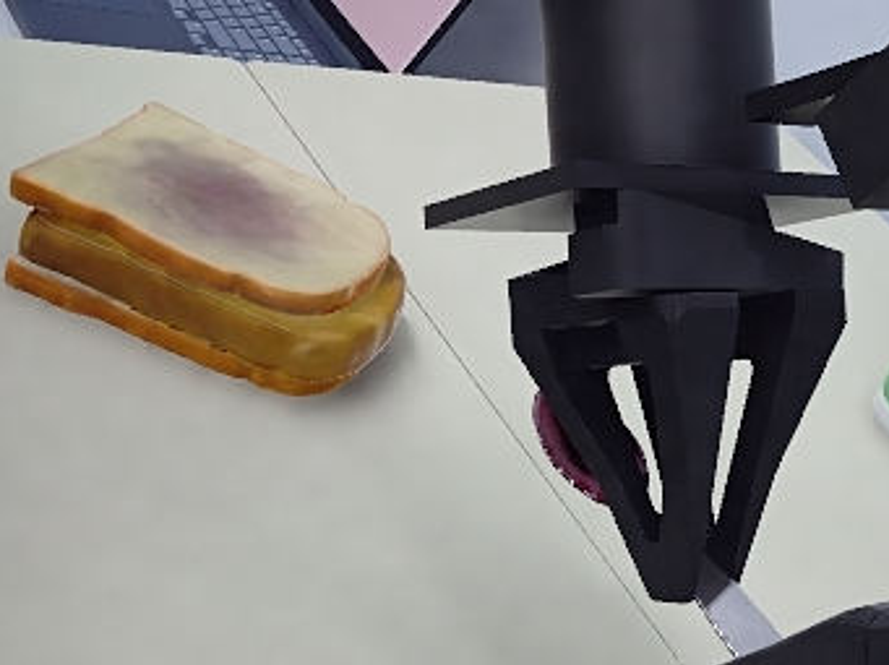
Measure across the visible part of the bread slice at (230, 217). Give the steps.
Real size ≈ 14.1 cm
Edges: (75, 145), (375, 285)
Size in pixels = sqrt((375 - 75)^2 + (285 - 145)^2) = 331 px
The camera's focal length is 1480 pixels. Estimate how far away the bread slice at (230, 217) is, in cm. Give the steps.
Depth = focal length * real size / size in pixels = 1480 * 14.1 / 331 = 63.0 cm
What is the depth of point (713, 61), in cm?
34.1
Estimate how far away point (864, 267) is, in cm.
93.0
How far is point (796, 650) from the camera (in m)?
0.294
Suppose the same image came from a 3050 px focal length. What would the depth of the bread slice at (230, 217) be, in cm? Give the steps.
Depth = focal length * real size / size in pixels = 3050 * 14.1 / 331 = 129.9 cm
